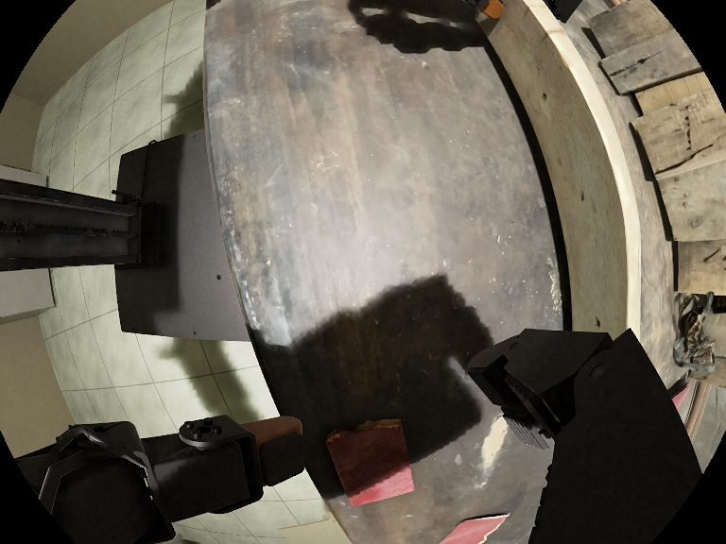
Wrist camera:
Tell me the distance between the camera and the pale wooden strip at (x=537, y=80).
=> Approximately 13 centimeters.
Which one is more distant from the lens: the surface at (x=218, y=442) or the cracked plank at (x=640, y=135)?
=> The cracked plank at (x=640, y=135).
How far is the surface at (x=619, y=100) from where the picture was taken?
=> Approximately 18 centimeters.
Camera-to-surface at (x=321, y=436) range?
=> Approximately 19 centimeters.
Give the depth of the surface at (x=456, y=203) relative to the camera.
=> Approximately 18 centimeters.
From the camera, how far is the surface at (x=489, y=216)?
=> Approximately 18 centimeters.
